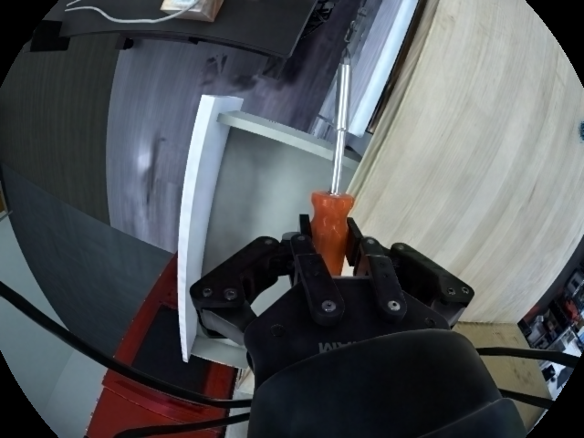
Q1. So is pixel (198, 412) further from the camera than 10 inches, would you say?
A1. Yes

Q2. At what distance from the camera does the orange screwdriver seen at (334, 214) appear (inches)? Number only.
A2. 5.5

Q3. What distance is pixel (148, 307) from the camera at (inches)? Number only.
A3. 28.8

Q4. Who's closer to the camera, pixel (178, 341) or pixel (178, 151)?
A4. pixel (178, 341)

